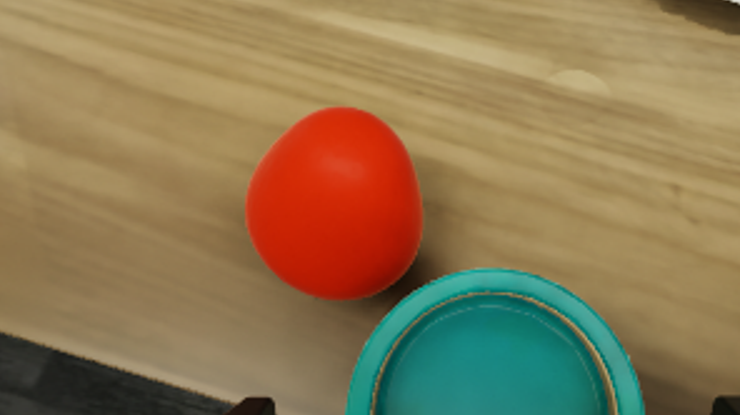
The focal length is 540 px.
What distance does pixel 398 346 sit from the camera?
0.325 feet

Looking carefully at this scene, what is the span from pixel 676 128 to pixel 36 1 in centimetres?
22.6

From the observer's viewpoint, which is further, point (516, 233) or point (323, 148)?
point (516, 233)

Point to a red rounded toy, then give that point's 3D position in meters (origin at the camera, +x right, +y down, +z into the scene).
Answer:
[351, 241], at (-0.002, 0.007, 0.122)

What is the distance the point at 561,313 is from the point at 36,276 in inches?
5.97

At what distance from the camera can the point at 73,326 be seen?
0.167m

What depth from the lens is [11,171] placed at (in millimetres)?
189

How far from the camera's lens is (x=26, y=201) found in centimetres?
18.4

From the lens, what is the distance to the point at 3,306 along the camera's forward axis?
172 mm

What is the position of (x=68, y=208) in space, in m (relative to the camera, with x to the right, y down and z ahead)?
(-0.088, 0.000, 0.181)

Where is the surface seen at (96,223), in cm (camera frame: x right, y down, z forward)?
(-7.9, 0.5, 17.7)

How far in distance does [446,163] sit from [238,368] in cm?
8.3

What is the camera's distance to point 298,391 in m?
0.150

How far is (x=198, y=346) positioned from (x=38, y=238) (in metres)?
0.061

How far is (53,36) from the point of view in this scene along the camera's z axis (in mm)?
207

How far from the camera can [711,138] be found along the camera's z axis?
15.6cm
